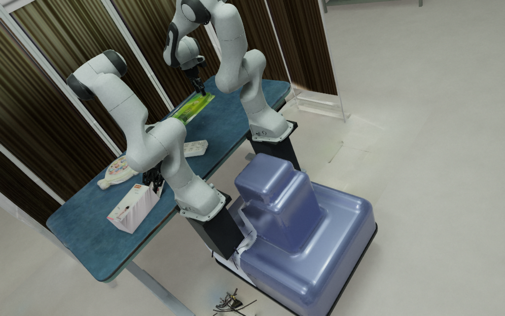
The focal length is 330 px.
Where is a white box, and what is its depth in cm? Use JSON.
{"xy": [126, 212], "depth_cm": 144.0}
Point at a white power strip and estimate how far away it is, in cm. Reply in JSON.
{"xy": [196, 151], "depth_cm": 170.4}
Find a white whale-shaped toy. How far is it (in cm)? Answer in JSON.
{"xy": [114, 171], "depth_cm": 181.1}
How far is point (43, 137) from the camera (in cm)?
207.9
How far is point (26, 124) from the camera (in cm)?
200.4
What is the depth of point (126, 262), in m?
1.380
